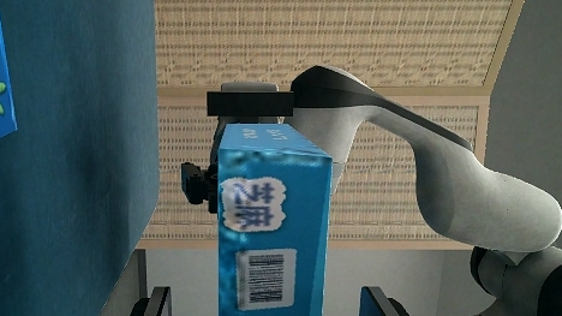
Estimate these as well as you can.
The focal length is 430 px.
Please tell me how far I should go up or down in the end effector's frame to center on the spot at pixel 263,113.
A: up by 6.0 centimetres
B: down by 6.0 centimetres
A
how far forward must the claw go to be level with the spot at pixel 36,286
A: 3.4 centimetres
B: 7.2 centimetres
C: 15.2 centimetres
C
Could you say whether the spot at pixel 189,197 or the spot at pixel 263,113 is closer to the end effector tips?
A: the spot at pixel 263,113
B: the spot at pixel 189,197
B
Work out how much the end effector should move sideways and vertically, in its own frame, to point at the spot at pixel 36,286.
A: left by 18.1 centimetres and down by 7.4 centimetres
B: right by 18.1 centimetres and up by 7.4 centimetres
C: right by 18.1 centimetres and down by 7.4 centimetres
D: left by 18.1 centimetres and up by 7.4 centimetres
A
